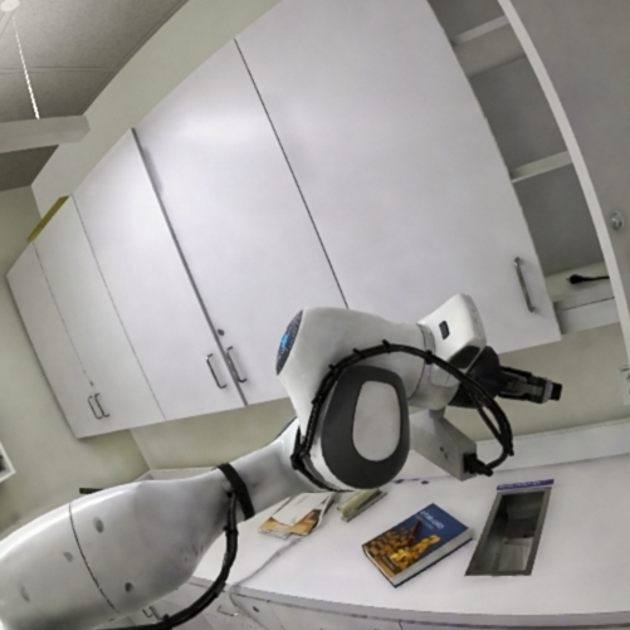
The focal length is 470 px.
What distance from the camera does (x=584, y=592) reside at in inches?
28.47

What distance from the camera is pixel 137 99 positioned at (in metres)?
1.686

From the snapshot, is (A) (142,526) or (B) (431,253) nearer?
(A) (142,526)

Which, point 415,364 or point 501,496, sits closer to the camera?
point 415,364

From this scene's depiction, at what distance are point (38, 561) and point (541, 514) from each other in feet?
3.725

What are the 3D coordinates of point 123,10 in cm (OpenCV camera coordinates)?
(-65.1, -105.9, 131.1)

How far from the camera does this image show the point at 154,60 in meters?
1.586

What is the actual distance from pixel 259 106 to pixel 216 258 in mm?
423

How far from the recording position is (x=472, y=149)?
827mm

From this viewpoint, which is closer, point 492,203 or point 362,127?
point 492,203

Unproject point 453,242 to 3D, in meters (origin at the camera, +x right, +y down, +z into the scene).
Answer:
(0.273, -0.148, 0.906)

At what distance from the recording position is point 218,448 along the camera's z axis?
205.2cm

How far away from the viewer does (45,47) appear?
1.277m

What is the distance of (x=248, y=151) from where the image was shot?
110.0 cm

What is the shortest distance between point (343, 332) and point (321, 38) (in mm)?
781

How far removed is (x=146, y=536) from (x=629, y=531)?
1023 mm

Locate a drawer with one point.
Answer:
(265, 614)

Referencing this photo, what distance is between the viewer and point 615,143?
490mm
